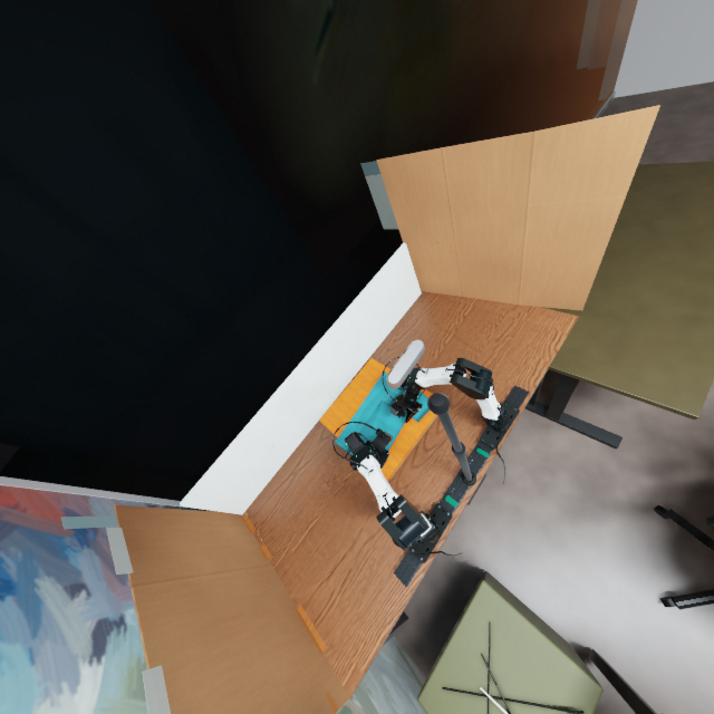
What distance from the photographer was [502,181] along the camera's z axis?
976 millimetres

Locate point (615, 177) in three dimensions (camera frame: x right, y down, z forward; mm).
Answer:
(782, -542, 826)

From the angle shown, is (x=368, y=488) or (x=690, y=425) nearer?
(x=368, y=488)

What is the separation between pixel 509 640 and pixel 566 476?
0.929 m

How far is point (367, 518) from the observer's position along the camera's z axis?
3.849 feet

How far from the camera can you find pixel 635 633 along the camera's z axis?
3.931ft

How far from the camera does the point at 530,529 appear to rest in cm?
150.8

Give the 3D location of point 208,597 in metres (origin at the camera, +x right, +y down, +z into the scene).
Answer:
(-0.482, 0.779, 0.884)

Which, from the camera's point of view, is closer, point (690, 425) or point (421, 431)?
point (421, 431)

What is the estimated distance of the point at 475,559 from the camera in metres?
1.530

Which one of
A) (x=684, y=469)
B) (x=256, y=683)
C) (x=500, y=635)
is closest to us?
(x=256, y=683)

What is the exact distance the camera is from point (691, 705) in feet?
3.481

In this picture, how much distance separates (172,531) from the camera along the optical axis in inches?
40.17

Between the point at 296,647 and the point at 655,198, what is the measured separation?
8.673ft

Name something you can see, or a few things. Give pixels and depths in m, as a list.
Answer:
- board [355, 389]: 1.434 m
- olive-green box [543, 679]: 0.921 m

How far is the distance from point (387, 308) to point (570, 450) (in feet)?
4.517

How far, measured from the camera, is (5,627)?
1.766ft

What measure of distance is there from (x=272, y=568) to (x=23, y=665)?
822mm
